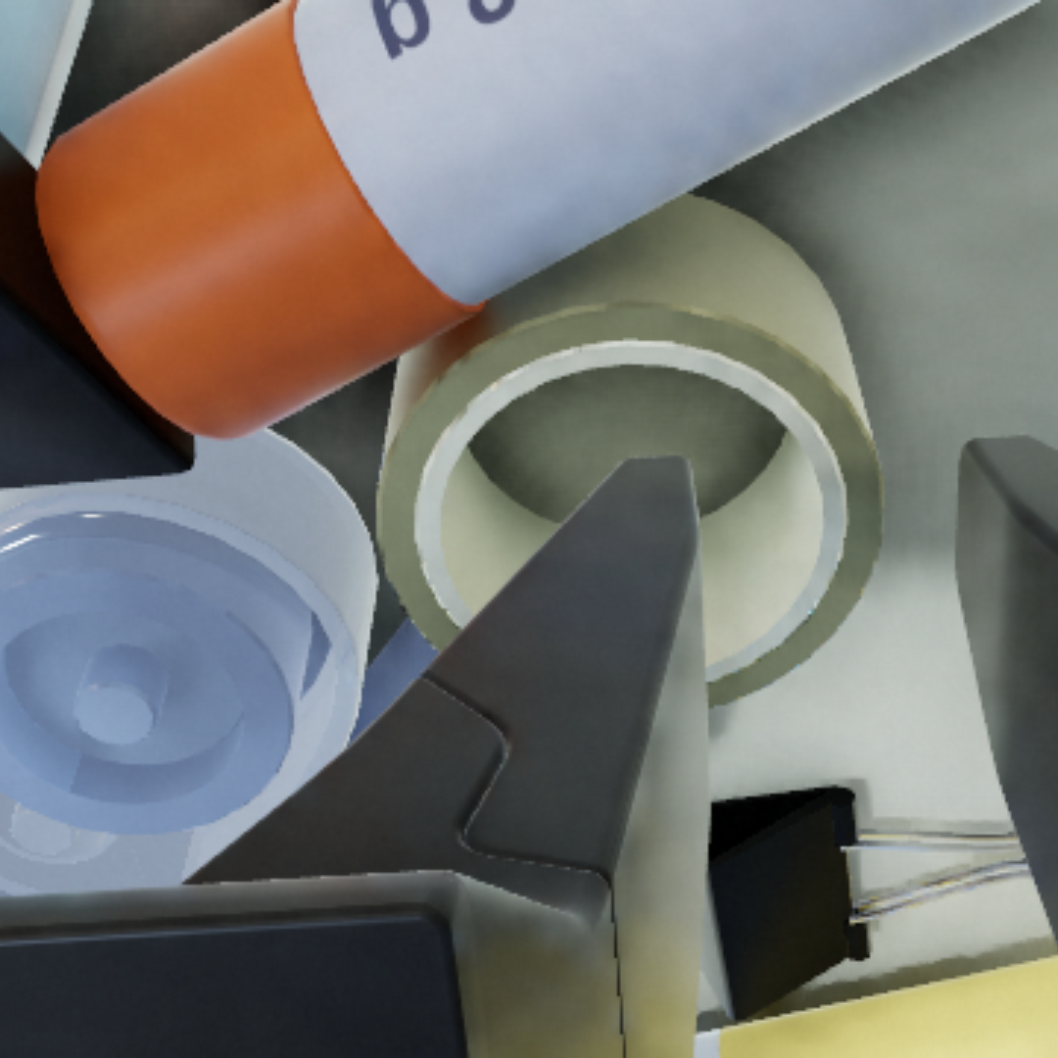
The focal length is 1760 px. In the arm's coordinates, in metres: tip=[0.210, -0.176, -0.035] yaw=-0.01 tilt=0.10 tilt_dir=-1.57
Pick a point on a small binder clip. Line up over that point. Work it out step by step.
Small binder clip: pixel (792, 847)
Where the gripper would land: (788, 359)
Gap right in the picture ≈ -0.001 m
Gap up in the picture ≈ -0.045 m
Picture right, in the arm's axes = (cos(yaw), sin(yaw)) = (cos(-0.01), sin(-0.01)) = (1.000, -0.010)
Picture up, in the arm's axes = (-sin(yaw), cos(yaw)) = (0.010, 1.000)
Move = gap right × picture right + gap up × picture up = -0.001 × (1.000, -0.010) + (-0.045) × (0.010, 1.000) = (-0.001, -0.045) m
Target = tip + move = (0.210, -0.176) + (-0.001, -0.045) = (0.209, -0.221) m
Length of the move = √((-0.001)² + (-0.045)²) = 0.045 m
Lined up to begin with (within 0.02 m)? 0.045 ≥ 0.02, so no
